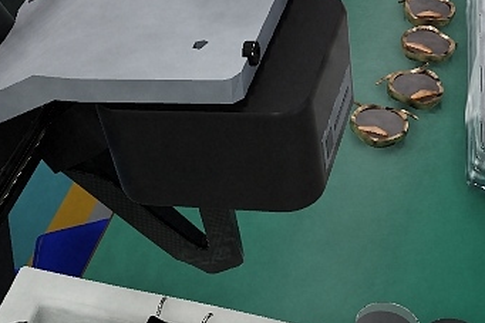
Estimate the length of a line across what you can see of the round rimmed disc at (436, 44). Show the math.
Real size: about 4.5 cm
Edge pixels: (401, 44), (457, 44)
Apparent size = 457 - 401 = 56 px
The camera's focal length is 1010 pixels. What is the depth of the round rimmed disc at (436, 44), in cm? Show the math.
Depth = focal length * real size / apparent size = 1010 * 4.5 / 56 = 81.2 cm
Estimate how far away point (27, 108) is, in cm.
19.4
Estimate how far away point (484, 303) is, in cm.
63.2
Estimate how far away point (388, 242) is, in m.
0.665
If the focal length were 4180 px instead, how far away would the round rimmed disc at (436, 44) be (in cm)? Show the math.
Depth = focal length * real size / apparent size = 4180 * 4.5 / 56 = 335.9 cm
